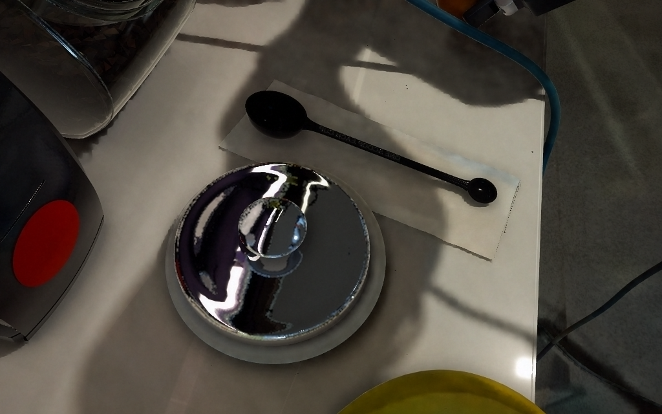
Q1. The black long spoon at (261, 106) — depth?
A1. 40.9 centimetres

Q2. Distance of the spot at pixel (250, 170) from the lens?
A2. 35.6 centimetres

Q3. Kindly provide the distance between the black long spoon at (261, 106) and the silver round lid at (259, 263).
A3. 14.9 centimetres

